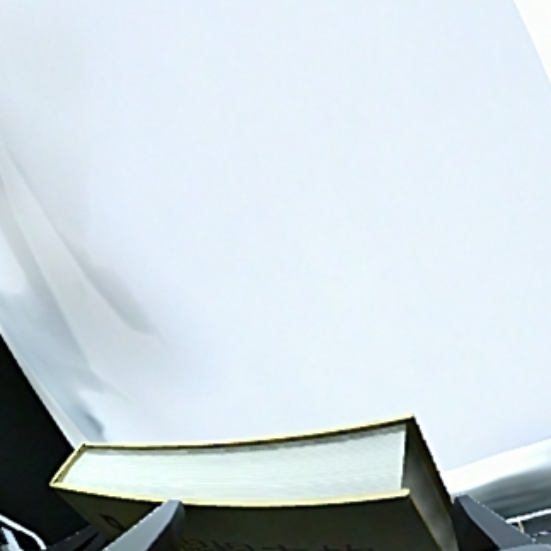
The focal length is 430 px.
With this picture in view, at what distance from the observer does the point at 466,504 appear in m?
0.117

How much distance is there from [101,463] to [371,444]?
0.410 feet

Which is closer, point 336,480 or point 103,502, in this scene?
point 336,480

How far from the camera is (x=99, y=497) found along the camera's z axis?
15.4 cm

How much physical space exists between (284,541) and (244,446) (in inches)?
1.50

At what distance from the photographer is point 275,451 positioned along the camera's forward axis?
14.2 centimetres

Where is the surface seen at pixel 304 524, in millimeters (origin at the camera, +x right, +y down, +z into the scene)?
(8, 76, 118)

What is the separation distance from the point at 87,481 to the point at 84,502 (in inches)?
0.41

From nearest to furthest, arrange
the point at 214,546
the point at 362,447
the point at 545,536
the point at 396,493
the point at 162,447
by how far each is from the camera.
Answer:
1. the point at 396,493
2. the point at 362,447
3. the point at 214,546
4. the point at 162,447
5. the point at 545,536

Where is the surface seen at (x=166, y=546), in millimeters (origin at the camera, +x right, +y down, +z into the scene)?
(-33, 82, 111)

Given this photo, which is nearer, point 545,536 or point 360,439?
point 360,439

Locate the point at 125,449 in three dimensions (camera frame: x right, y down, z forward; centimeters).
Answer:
(-6.8, 8.0, 18.0)

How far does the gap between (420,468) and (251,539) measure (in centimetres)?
6.2

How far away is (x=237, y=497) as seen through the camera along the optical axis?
0.422 feet

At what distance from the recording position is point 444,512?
0.465 feet

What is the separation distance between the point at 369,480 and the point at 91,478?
0.126m

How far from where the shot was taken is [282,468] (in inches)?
5.22

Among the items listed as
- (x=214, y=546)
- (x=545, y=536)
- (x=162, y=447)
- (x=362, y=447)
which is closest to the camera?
(x=362, y=447)

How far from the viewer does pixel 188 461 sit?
15.6 centimetres

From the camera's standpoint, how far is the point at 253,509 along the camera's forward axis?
12.0cm

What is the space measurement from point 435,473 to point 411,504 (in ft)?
0.127

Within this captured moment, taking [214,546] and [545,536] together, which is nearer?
[214,546]

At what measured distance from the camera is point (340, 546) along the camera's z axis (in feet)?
0.397
